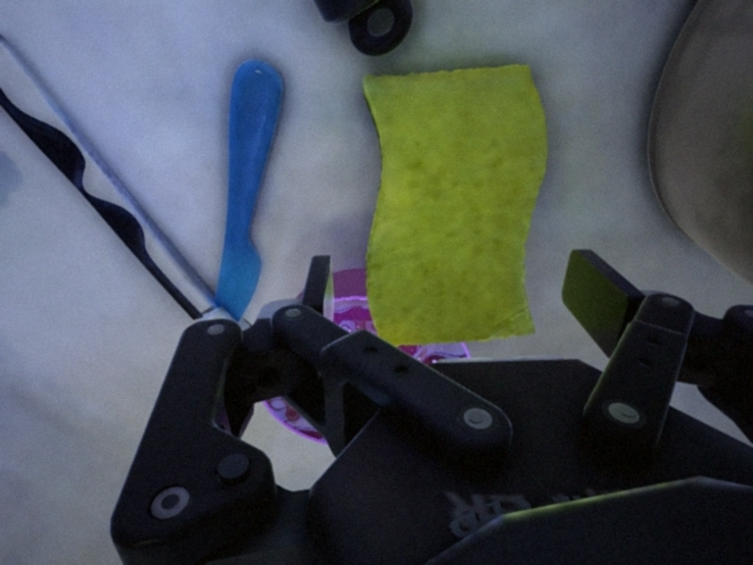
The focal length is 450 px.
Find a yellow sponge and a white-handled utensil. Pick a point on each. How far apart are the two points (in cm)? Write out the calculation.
Yellow sponge: at (464, 223), depth ≈ 19.0 cm
White-handled utensil: at (37, 120), depth ≈ 20.6 cm
Gap across the image ≈ 20.0 cm
Depth gap = 20.6 − 19.0 = 1.6 cm
Total distance = √(gap across the image² + depth gap²) = √(20.0² + 1.6²) = 20.1 cm
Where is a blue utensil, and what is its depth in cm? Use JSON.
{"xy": [251, 121], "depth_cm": 20.6}
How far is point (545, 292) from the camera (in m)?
0.275
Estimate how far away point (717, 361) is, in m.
0.116
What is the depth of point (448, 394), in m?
0.082
